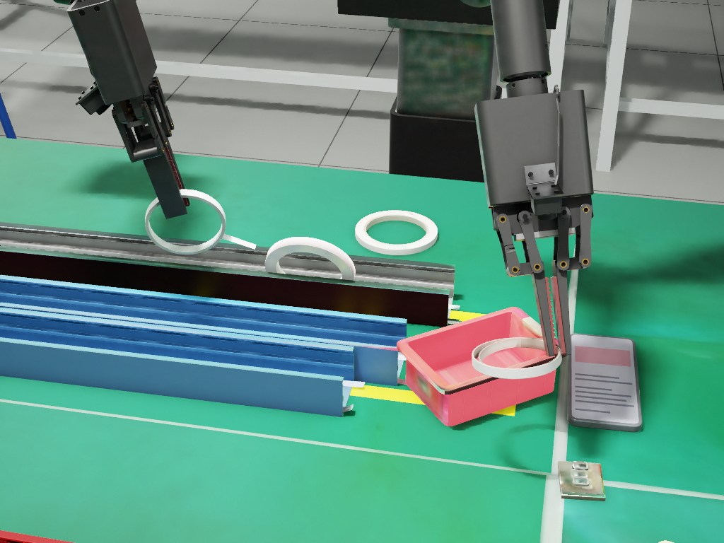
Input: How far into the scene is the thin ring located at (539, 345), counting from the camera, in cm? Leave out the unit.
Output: 105.9
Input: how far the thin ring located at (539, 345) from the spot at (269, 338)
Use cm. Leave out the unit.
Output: 28.6
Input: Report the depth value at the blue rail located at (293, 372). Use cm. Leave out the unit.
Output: 113.0
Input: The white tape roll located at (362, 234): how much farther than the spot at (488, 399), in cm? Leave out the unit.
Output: 31.1
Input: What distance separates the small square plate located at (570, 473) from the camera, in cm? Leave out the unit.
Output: 106.7
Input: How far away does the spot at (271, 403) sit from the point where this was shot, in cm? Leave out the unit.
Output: 114.9
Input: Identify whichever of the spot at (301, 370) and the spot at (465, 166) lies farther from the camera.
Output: spot at (465, 166)
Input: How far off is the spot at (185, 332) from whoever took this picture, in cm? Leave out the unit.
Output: 119.0
